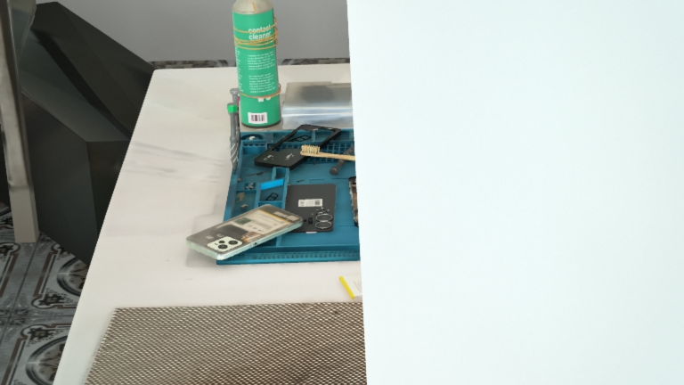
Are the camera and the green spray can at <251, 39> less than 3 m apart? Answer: No
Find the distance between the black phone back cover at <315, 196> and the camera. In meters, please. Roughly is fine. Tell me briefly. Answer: Maybe 3.4 m.
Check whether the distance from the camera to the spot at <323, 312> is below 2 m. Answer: No
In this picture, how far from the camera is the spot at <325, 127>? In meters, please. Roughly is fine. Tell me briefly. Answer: 3.6 m.
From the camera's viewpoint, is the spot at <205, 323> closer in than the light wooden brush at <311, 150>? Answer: Yes
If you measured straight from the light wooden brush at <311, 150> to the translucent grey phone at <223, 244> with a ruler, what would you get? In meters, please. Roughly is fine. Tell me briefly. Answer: Straight line: 0.4 m.
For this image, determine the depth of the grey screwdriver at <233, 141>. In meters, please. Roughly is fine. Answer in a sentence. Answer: The grey screwdriver at <233, 141> sits about 3.4 m away.
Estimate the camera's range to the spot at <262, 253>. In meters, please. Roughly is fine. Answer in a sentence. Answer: It's roughly 3.2 m from the lens.
